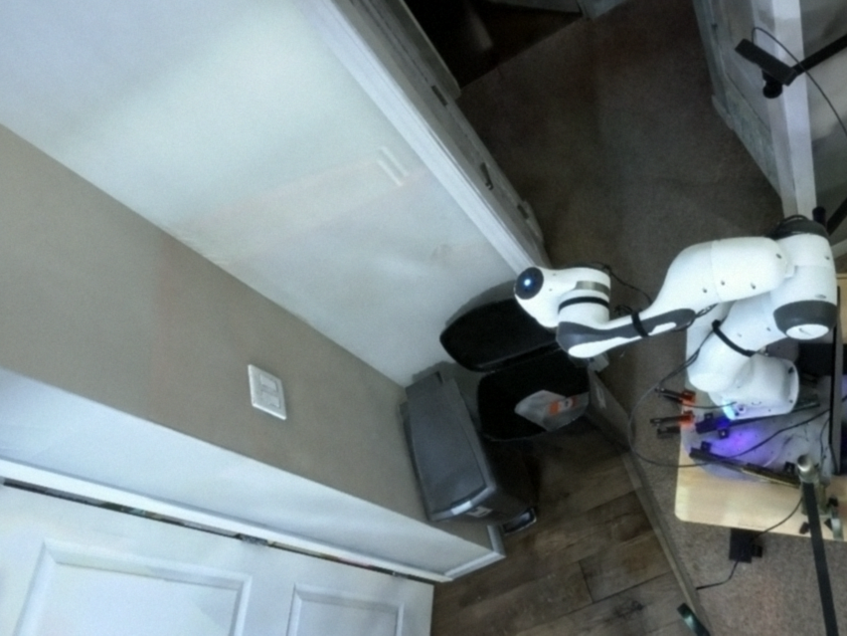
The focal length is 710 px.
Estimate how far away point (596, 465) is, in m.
2.737
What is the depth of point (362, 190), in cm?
177.0
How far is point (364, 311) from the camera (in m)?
2.163
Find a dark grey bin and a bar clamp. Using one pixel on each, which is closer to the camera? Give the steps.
Dark grey bin: at (436, 451), depth ≈ 230.7 cm
Bar clamp: at (662, 432), depth ≈ 196.3 cm
Depths: 196.3 < 230.7
Closer: bar clamp
